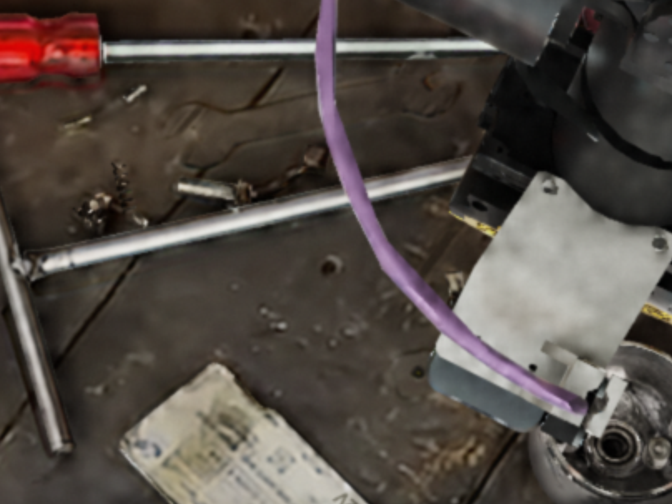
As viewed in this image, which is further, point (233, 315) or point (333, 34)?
point (233, 315)

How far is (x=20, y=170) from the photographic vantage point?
113.3 centimetres

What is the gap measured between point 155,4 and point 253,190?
0.272 feet

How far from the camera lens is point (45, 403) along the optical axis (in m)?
1.09

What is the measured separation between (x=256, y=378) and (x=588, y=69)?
0.20 metres

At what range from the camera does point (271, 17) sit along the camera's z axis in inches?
46.00

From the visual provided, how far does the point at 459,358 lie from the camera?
1.01 metres

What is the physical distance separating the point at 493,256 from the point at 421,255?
12.5cm

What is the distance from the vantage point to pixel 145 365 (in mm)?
1107

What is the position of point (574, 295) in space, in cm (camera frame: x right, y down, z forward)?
(7.6, 1.4, 100.9)

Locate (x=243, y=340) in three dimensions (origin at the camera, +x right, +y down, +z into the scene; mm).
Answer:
(-32, 31, 1114)

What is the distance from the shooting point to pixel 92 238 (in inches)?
44.29

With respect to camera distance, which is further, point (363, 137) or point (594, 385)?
point (363, 137)

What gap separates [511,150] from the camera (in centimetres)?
103.4

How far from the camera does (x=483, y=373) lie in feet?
3.32

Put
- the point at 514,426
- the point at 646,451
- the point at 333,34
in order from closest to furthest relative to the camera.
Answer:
the point at 333,34 < the point at 514,426 < the point at 646,451

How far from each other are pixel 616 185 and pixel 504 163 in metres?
0.04

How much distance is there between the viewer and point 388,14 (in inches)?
46.20

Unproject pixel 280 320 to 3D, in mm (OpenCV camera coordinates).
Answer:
(-20, 24, 1119)

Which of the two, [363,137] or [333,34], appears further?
[363,137]

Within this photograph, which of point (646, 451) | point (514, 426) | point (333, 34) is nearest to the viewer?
point (333, 34)

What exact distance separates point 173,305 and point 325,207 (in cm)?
6.5

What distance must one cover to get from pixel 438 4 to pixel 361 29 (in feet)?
0.71
